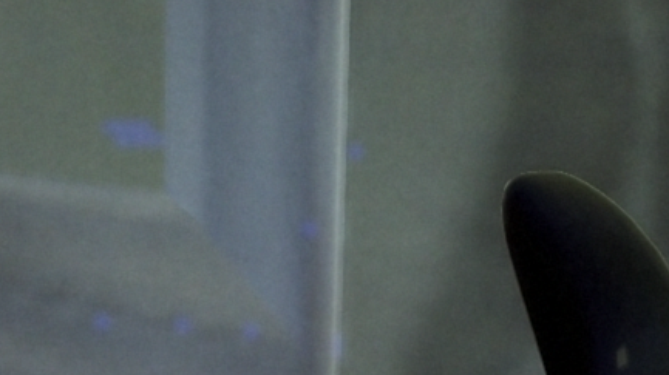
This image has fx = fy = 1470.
the spot at <390, 119> depth value	24.7cm
the spot at <603, 77> camera depth	21.9cm
distance camera to the spot at <345, 209>	25.5cm
the spot at <51, 147> depth (from camera)	31.2cm
the spot at <303, 54> depth value	27.4cm
3D dist the spot at <303, 54> to the spot at <603, 77>	7.2cm
lens-to-spot at <27, 258> distance	33.6cm
the spot at <332, 118> observed depth	26.5cm
